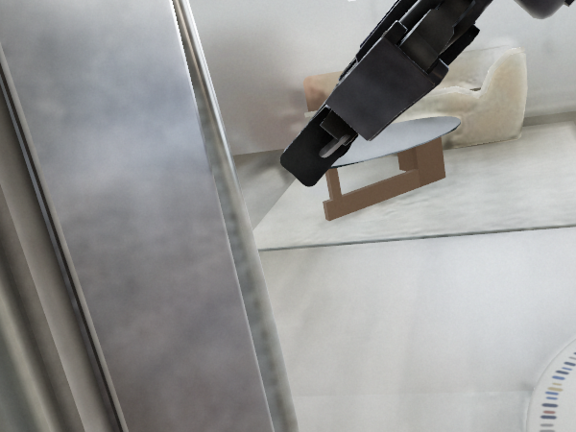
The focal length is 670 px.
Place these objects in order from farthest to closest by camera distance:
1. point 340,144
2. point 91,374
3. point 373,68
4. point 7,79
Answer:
point 340,144
point 373,68
point 91,374
point 7,79

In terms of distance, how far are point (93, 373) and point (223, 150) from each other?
141 millimetres

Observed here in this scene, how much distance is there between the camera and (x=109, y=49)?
0.600 ft

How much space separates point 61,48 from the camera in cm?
16.3

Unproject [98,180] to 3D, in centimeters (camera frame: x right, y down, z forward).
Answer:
(-4.9, -0.9, 17.3)

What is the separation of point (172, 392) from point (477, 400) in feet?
6.435

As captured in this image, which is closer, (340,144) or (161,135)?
(161,135)

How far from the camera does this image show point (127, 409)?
17.6 cm

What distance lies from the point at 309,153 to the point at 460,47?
0.085 metres

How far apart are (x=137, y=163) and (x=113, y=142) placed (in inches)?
0.49

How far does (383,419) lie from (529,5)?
6.190ft

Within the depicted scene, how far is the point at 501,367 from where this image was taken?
2130 mm

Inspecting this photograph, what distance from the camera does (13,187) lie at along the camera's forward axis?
0.143 m

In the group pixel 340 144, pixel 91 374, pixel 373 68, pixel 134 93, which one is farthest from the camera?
pixel 340 144

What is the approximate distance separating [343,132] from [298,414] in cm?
192.9

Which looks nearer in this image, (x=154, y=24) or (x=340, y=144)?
(x=154, y=24)

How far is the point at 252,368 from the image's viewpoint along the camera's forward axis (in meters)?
0.259

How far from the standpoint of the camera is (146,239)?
0.192 m

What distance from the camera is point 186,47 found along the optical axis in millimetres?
268

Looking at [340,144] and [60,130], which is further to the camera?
[340,144]

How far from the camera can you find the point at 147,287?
19.1 centimetres

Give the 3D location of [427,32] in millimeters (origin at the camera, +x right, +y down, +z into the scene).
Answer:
(52, -68, 246)

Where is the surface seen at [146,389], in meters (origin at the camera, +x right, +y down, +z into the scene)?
(-0.039, 0.048, 0.186)
